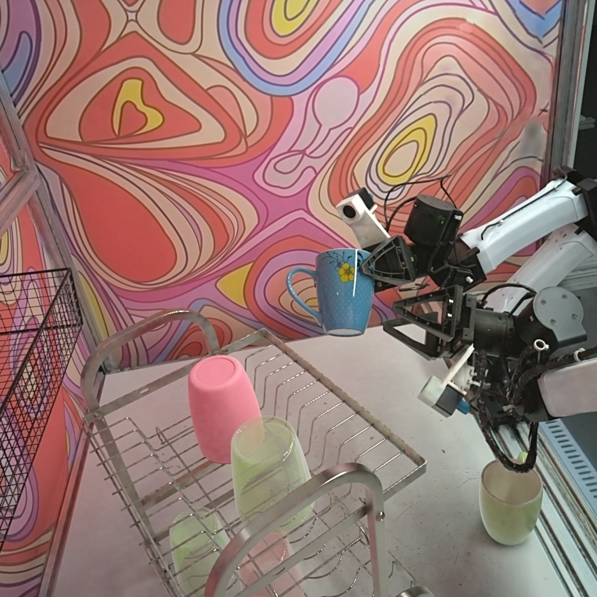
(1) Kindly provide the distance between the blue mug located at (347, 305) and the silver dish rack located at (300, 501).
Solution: 13.3 inches
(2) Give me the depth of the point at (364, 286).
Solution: 29.9 inches
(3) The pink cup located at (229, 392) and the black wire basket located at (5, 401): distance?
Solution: 8.2 inches
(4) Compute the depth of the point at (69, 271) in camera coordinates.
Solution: 28.9 inches
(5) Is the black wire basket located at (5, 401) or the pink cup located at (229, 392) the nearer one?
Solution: the black wire basket
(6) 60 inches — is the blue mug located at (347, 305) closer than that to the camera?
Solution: yes
